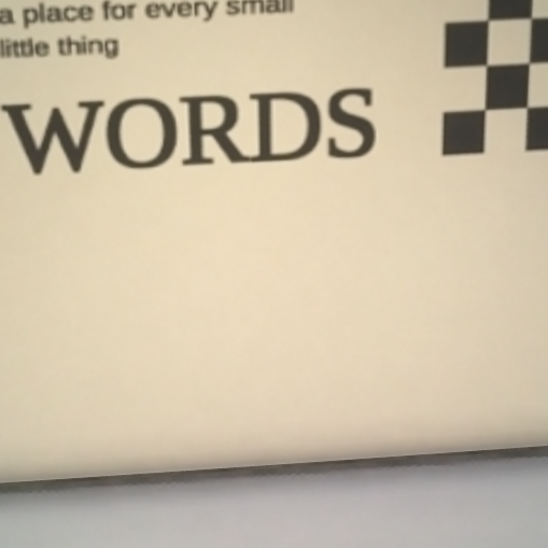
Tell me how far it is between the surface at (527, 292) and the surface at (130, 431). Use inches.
I get 2.6 inches.
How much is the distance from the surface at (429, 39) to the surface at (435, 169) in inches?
Looks like 0.8 inches.
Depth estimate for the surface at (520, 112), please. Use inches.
11.3 inches or so.
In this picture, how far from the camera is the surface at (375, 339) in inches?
Around 11.8 inches.
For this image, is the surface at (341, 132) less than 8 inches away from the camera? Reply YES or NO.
NO
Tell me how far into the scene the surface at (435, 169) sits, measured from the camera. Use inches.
Somewhere near 11.4 inches.
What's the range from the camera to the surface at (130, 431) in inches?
It's 11.8 inches away.
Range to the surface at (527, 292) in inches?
Its depth is about 11.8 inches.
